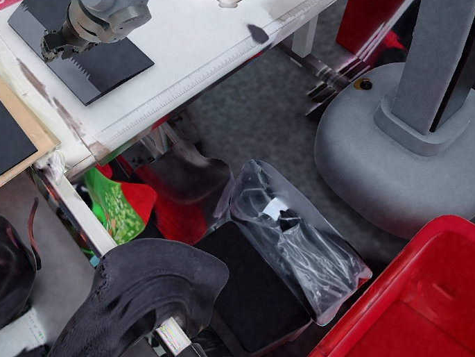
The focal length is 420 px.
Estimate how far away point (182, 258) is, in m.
0.677
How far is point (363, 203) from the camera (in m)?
1.299
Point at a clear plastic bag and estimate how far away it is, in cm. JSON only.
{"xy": [271, 212], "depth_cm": 92.8}
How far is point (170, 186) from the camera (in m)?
1.196
